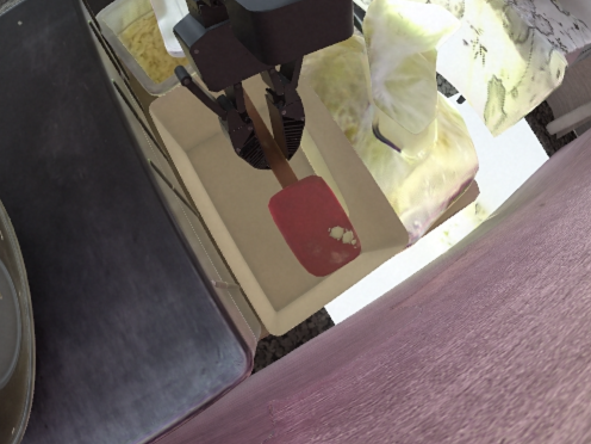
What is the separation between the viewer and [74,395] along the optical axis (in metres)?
0.229

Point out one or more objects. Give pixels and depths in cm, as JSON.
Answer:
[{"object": "red spatula", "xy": [298, 213], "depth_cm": 33.2}]

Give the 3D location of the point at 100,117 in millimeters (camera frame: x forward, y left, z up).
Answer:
(273, 166, 88)

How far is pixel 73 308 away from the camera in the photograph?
243 mm

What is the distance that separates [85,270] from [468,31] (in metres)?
0.633

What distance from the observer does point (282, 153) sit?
34.7 cm

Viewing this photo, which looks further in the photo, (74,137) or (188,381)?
(74,137)

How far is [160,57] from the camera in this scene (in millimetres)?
468

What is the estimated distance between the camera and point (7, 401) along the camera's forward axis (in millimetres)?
205

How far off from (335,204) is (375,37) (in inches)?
8.83

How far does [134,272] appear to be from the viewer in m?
0.252

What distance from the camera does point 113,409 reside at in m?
0.230

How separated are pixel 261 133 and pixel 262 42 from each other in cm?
21.4

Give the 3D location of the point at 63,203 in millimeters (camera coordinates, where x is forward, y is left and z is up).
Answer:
(257, 188, 15)

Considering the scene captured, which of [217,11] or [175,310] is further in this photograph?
[175,310]

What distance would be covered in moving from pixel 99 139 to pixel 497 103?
62.8 cm

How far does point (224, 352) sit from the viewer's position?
24.6cm

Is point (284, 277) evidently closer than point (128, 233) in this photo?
No
